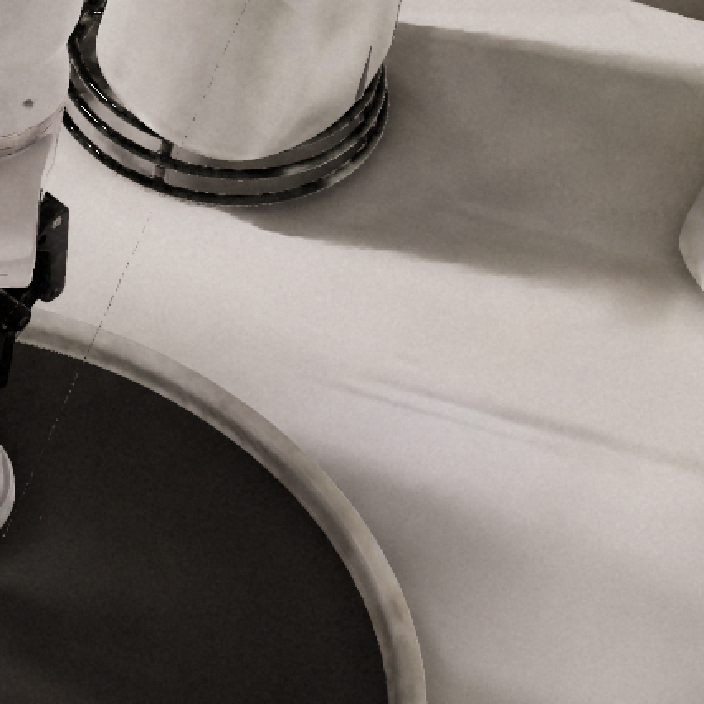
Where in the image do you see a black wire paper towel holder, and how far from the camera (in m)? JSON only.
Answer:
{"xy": [364, 111], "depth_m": 2.945}

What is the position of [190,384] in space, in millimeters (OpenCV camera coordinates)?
(-73, 15, 2777)

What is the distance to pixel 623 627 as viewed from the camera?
9.032ft

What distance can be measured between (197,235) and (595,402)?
0.674 feet

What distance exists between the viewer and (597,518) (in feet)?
9.18

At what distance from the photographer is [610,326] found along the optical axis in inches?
113.82

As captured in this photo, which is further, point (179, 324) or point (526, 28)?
point (526, 28)

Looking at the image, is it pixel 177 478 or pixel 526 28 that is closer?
pixel 177 478

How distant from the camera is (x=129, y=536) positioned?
272.0 centimetres

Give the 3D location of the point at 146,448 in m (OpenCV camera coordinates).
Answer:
(-0.092, 0.043, 2.761)

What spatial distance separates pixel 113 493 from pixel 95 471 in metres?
0.01

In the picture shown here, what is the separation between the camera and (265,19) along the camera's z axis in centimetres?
283.1

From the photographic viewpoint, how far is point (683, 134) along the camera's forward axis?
2995mm

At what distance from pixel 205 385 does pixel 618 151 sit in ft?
1.00

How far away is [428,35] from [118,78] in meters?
0.20

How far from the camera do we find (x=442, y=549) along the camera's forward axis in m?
2.77

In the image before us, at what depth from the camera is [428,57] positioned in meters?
3.01
